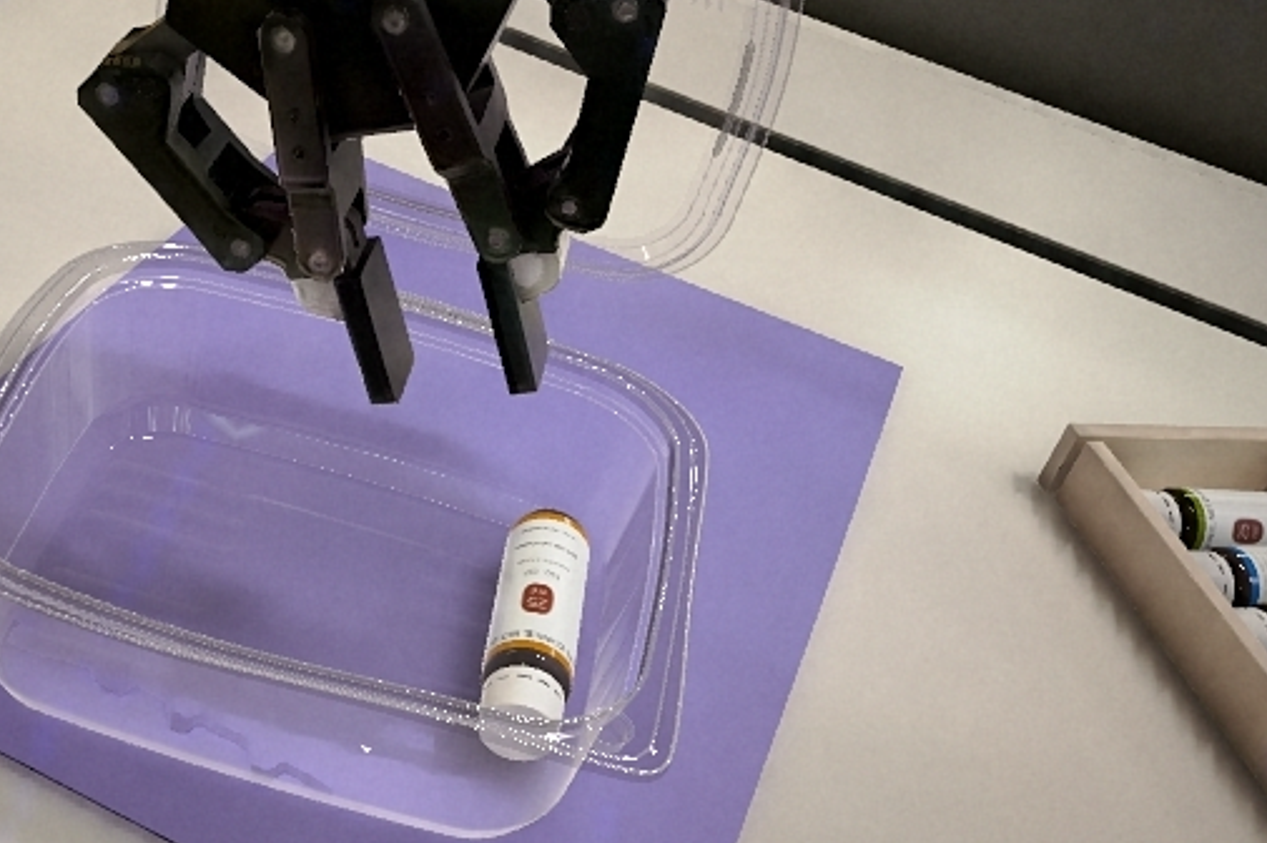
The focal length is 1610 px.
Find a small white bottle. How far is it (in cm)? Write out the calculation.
Pixel: (525, 633)
Edge pixels: (496, 596), (581, 609)
Span in pixels = √((581 - 496)² + (609 - 596)²) = 86 px
Real span ≈ 2.3 cm
Distance = focal length × real span / span in pixels = 1610 × 2.3 / 86 = 43.1 cm
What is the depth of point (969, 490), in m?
0.559
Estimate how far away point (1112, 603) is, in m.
0.524
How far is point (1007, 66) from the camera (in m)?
0.856
